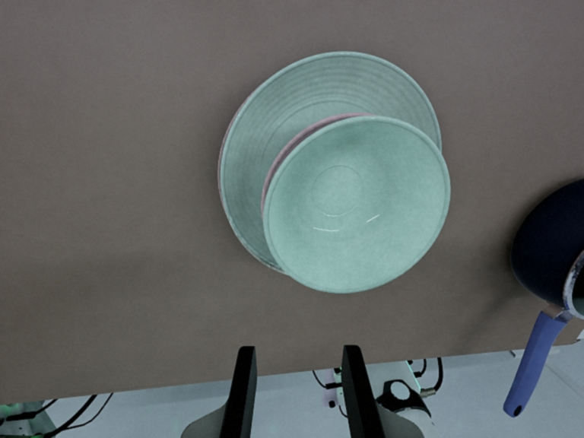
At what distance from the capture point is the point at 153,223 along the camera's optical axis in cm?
28.9

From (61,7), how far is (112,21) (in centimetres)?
3.6

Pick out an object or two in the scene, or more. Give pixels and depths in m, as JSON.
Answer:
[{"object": "green bowl", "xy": [383, 219], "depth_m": 0.243}, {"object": "dark blue saucepan", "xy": [549, 258], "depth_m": 0.324}]

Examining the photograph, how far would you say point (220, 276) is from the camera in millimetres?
330

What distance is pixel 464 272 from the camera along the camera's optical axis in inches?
15.43

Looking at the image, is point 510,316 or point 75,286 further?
point 510,316

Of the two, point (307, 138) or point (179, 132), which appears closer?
point (307, 138)

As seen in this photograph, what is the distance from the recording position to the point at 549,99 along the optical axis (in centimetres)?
30.2

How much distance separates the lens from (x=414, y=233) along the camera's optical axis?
0.220m

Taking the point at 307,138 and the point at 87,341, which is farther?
the point at 87,341

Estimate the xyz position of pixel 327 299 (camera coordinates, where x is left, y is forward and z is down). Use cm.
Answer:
(-4.9, 37.3, 11.2)

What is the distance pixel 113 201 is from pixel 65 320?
0.171 metres

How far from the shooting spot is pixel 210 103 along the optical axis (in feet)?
0.824

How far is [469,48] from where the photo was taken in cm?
26.7

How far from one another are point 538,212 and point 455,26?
0.250 meters

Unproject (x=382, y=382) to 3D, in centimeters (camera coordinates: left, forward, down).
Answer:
(-17.9, 53.8, 32.5)

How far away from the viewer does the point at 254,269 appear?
334 millimetres

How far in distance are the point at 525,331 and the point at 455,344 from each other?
0.442 feet
